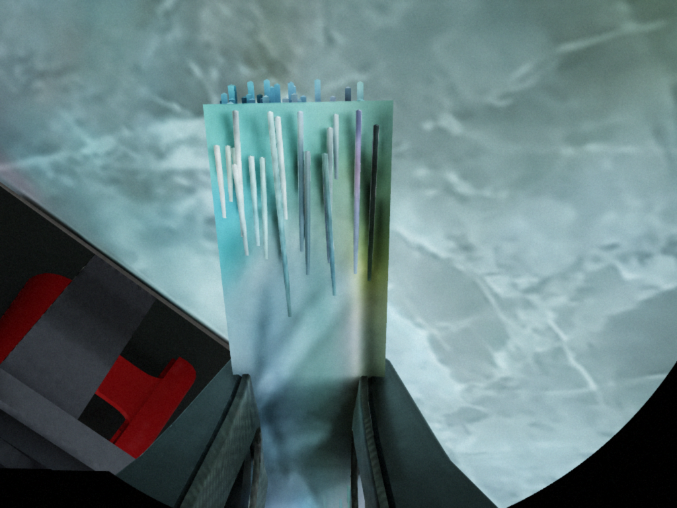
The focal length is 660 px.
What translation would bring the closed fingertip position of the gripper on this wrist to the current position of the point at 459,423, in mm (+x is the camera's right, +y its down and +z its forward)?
(51, 41, 135)

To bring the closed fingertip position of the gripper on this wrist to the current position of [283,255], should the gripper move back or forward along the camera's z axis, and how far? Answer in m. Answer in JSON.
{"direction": "back", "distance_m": 0.021}

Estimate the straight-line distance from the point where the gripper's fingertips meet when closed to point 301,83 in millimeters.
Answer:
102

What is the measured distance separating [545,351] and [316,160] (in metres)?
0.16

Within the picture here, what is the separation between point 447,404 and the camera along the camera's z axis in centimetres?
24.2

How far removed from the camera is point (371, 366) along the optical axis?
0.329 ft

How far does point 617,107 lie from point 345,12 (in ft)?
0.25

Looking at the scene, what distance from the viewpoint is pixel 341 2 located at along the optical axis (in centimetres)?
17.1

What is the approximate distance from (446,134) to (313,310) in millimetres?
106

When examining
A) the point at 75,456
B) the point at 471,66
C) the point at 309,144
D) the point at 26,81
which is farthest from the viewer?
the point at 75,456

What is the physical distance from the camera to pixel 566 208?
0.19 meters

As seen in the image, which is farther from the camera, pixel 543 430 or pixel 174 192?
pixel 543 430

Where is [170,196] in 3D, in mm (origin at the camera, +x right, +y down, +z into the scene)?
(-55, -19, 213)

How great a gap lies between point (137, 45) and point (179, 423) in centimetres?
13.5

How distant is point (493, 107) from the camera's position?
0.589 ft

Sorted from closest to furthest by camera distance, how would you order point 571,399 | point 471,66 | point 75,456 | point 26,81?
point 471,66, point 26,81, point 571,399, point 75,456

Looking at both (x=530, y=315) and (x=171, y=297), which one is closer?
(x=530, y=315)

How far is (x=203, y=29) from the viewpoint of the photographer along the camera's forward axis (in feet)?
0.59

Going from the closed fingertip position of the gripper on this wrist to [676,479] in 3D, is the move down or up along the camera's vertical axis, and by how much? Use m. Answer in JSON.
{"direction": "up", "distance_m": 0.017}

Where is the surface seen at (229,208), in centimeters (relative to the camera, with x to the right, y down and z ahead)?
(-1.4, -0.6, 8.7)

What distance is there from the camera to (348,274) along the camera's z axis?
0.303 ft

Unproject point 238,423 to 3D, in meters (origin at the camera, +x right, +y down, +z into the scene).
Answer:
(-0.014, 0.023, 0.089)

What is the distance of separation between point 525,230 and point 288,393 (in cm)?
11.8

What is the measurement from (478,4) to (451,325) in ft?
0.34

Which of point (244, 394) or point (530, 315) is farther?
point (530, 315)

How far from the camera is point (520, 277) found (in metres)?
0.21

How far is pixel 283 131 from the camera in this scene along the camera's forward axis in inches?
3.26
